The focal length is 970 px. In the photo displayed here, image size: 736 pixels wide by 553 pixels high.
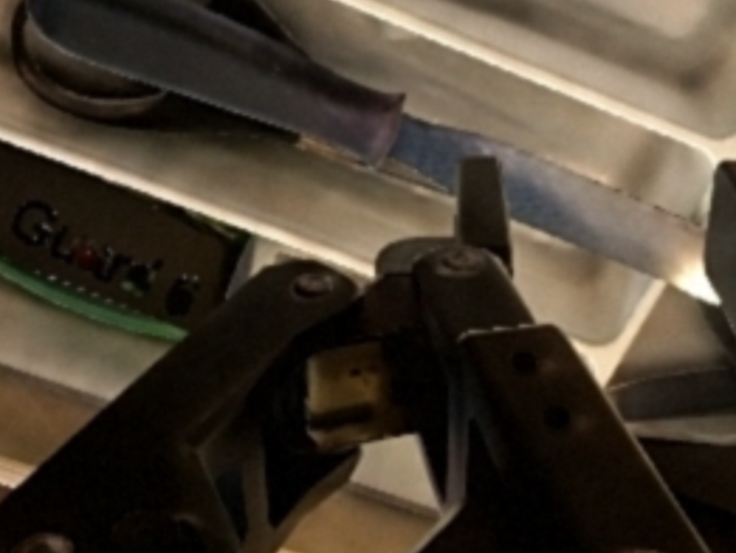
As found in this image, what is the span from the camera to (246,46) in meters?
0.327

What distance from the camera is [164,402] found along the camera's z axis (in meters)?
0.100

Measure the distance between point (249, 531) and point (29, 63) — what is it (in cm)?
29.3

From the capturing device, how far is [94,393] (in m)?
0.393

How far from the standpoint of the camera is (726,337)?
16.03 inches

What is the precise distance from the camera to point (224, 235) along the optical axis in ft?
1.325

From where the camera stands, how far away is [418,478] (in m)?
0.423

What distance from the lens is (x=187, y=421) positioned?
97 millimetres

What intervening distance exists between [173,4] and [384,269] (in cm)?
22.6

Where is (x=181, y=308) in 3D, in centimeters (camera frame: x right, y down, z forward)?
(-7.5, 1.2, 40.2)

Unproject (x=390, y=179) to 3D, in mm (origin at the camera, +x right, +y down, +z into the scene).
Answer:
(9, -40, 387)

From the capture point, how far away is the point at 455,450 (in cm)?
10.9

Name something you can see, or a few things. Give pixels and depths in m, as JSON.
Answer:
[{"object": "knife", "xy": [269, 69], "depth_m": 0.328}]
